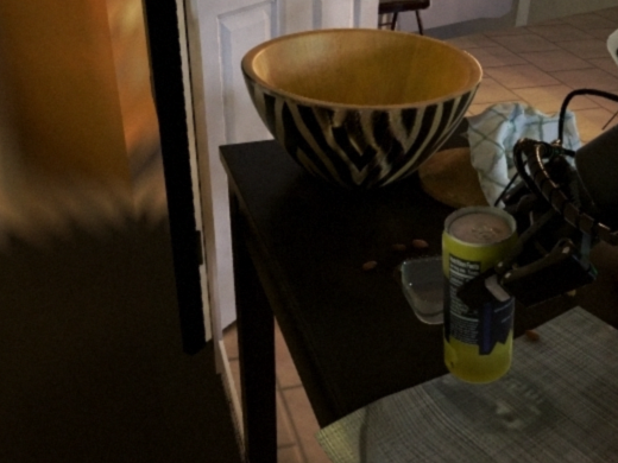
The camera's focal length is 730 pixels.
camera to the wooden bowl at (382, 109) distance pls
82.4 centimeters or so.

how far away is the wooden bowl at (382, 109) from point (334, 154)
About 9.1 centimeters.

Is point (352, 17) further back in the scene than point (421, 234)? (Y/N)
Y

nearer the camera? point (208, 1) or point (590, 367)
Going with point (590, 367).

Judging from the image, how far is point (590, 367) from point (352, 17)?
Approximately 142.8 centimeters.

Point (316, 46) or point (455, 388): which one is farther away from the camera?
The more distant is point (316, 46).

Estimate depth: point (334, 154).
The camera is 88.5 centimeters from point (334, 154).

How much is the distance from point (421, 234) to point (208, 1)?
That's roughly 81.3 centimeters.

